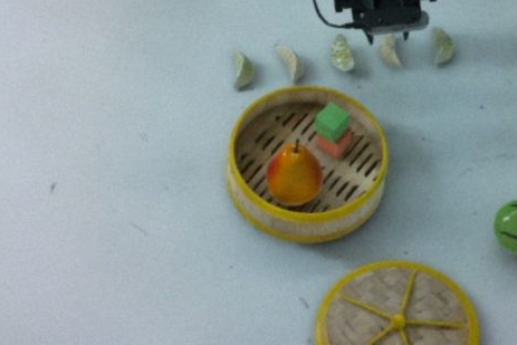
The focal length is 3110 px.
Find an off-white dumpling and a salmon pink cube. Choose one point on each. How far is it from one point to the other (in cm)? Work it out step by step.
Off-white dumpling: pixel (288, 54), depth ≈ 442.1 cm
Salmon pink cube: pixel (336, 152), depth ≈ 430.8 cm
Difference in the image plane ≈ 15.4 cm
Depth difference = 442.1 - 430.8 = 11.3 cm
Distance = √(difference in the image plane² + depth difference²) = √(15.4² + 11.3²) = 19.1 cm
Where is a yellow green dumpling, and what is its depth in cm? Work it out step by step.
Location: (239, 59)
Edges: (242, 53), (243, 85)
Span in the image = √((243 - 242)² + (85 - 53)²) = 32 px
Real span ≈ 4.6 cm
Depth = focal length × real span / span in the image = 3110 × 4.6 / 32 = 447.1 cm
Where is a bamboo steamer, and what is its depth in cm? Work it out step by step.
Location: (256, 113)
Edges: (227, 154), (385, 174)
Span in the image = √((385 - 227)² + (174 - 154)²) = 159 px
Real span ≈ 21.8 cm
Depth = focal length × real span / span in the image = 3110 × 21.8 / 159 = 426.4 cm
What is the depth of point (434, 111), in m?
4.411
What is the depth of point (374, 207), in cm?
430.2
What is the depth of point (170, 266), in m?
4.239
